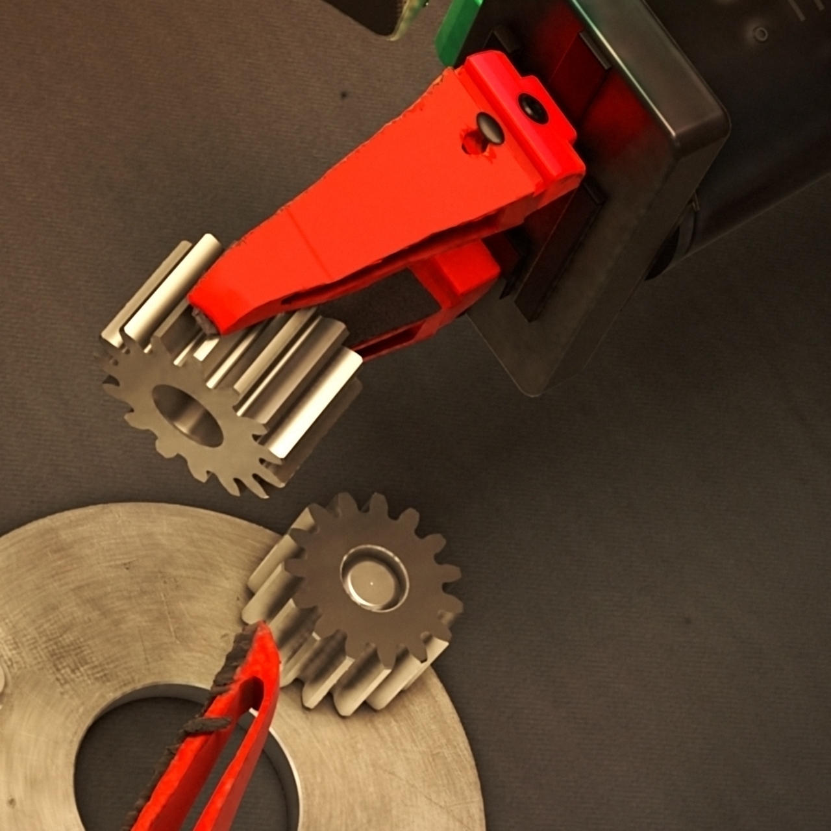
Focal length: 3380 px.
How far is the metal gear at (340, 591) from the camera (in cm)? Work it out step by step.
Real size ~ 4.1 cm
Edges: (282, 537), (424, 669)
Size in pixels = sqrt((424 - 282)**2 + (669 - 537)**2) = 194 px
Depth = focal length * real size / size in pixels = 3380 * 4.1 / 194 = 71.4 cm
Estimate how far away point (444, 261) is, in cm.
65.7
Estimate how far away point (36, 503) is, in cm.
74.4
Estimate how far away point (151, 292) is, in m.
0.600
